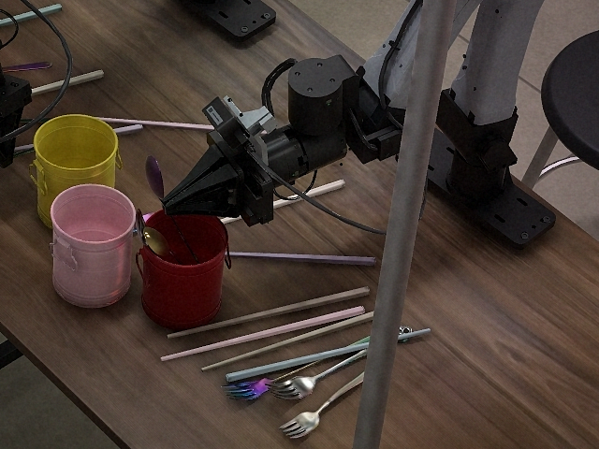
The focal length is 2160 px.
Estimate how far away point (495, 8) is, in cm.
228.4
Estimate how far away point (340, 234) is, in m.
2.47
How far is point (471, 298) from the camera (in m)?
2.42
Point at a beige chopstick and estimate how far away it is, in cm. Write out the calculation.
Location: (295, 307)
Opposite edges: (166, 336), (369, 290)
Size in the image = sqrt((369 - 166)^2 + (336 - 290)^2) = 208 px
Actual size: about 23.6 cm
Distance = focal length * actual size / size in the image = 2160 * 23.6 / 208 = 245.1 cm
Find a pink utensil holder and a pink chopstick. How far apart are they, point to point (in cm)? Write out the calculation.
Pink utensil holder: pixel (88, 273), depth: about 232.7 cm
Pink chopstick: pixel (347, 311), depth: about 238.5 cm
Difference in the image plane: about 28.4 cm
Depth difference = 238.5 - 232.7 = 5.8 cm
Distance = sqrt(difference in the image plane^2 + depth difference^2) = sqrt(28.4^2 + 5.8^2) = 29.0 cm
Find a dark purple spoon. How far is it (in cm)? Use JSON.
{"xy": [158, 190], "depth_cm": 219.0}
